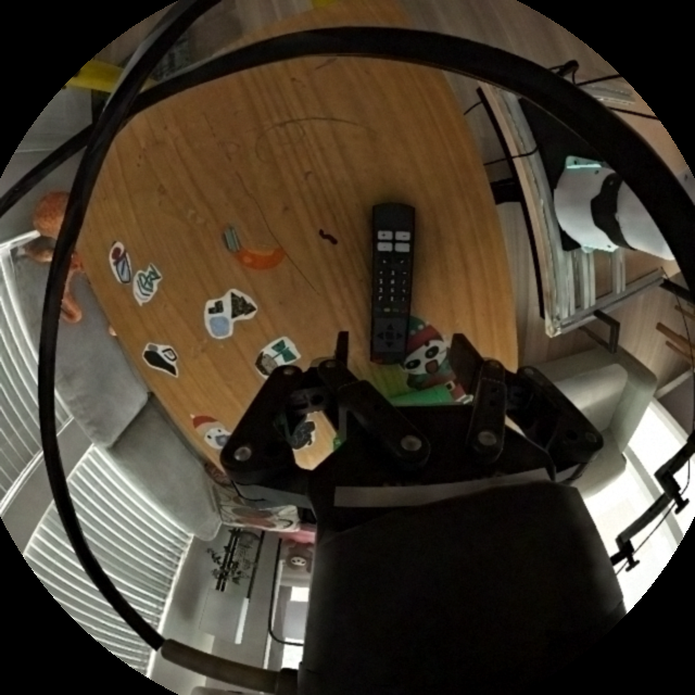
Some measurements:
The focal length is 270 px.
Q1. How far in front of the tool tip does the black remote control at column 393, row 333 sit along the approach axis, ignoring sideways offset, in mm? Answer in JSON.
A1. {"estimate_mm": 78}

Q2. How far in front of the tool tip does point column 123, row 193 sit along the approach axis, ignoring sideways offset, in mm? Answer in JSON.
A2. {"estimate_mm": 96}

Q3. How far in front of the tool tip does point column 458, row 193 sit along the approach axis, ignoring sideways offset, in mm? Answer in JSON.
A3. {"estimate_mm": 97}

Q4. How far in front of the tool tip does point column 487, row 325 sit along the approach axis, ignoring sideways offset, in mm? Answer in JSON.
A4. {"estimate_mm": 97}

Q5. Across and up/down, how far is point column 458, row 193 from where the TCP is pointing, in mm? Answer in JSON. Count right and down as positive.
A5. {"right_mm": 62, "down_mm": -102}

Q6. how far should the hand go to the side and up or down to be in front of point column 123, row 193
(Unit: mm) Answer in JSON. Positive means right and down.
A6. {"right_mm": -303, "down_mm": -140}

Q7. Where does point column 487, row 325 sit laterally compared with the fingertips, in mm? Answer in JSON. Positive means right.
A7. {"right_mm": 112}

